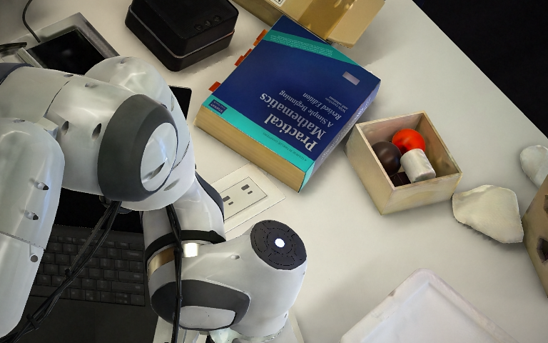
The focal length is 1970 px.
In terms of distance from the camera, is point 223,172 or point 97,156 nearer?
point 97,156

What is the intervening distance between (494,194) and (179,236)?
2.535ft

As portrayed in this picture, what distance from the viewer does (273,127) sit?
111.14 inches

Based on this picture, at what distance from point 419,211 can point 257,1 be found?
0.42m

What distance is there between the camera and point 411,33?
3.09m

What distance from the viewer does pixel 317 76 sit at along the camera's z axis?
9.549 ft

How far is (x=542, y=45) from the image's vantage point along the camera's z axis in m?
4.28

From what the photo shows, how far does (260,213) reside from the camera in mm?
2774

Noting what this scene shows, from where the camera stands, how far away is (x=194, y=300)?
7.266ft

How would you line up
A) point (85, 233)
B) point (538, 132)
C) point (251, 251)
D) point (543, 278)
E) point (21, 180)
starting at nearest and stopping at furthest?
point (21, 180) → point (251, 251) → point (85, 233) → point (543, 278) → point (538, 132)

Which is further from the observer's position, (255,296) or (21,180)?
(255,296)

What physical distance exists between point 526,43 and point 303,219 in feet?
5.25

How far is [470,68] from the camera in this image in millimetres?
3071

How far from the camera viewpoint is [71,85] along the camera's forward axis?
1.89 m

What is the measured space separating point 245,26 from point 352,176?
309 millimetres

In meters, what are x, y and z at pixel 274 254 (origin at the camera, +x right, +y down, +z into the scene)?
(0.000, 0.094, 2.218)

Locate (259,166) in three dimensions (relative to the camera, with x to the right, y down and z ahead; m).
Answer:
(-0.021, -0.008, 2.823)

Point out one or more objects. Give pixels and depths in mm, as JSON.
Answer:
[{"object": "white marbled cylinder", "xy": [413, 157], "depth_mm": 2821}]
